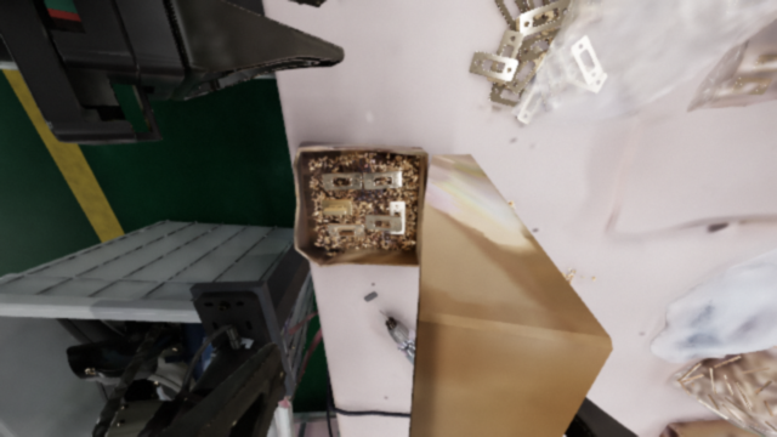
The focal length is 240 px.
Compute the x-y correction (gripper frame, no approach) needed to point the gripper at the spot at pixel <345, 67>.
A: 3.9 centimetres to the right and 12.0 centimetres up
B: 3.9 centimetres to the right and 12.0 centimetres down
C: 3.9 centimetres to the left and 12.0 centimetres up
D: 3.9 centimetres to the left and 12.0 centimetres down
C
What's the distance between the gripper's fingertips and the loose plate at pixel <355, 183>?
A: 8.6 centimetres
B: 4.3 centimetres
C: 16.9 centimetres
C
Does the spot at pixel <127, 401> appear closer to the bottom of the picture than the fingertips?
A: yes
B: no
A
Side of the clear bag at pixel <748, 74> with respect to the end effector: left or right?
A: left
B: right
B
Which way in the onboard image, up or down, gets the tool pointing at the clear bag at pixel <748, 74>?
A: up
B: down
A
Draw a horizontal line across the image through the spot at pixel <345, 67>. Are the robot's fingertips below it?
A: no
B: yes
B
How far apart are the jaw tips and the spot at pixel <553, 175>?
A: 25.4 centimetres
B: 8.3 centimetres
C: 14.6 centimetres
A
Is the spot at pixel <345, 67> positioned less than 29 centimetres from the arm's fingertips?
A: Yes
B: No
A
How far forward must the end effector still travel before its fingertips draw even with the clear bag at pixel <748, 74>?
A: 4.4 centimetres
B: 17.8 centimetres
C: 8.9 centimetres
B
